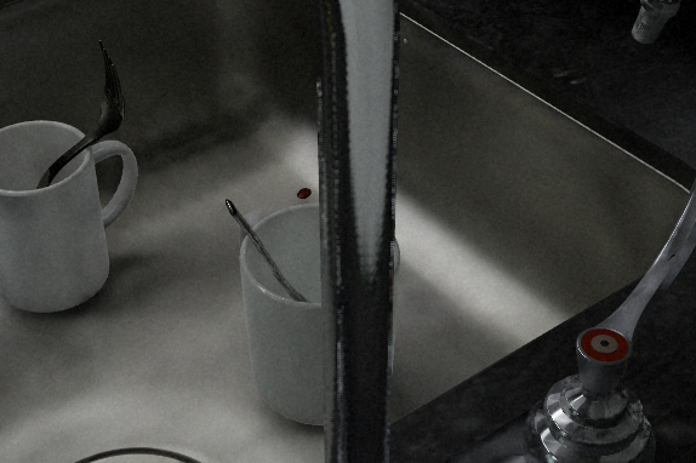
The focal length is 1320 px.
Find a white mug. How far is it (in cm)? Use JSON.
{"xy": [49, 234], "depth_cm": 71.3}
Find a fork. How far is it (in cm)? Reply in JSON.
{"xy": [114, 91], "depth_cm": 70.2}
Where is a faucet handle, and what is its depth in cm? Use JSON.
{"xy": [595, 371], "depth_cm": 41.7}
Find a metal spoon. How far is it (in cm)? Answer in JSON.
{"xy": [249, 228], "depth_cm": 56.1}
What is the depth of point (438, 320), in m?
0.730
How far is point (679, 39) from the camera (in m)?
0.678
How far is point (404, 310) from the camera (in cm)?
73.8
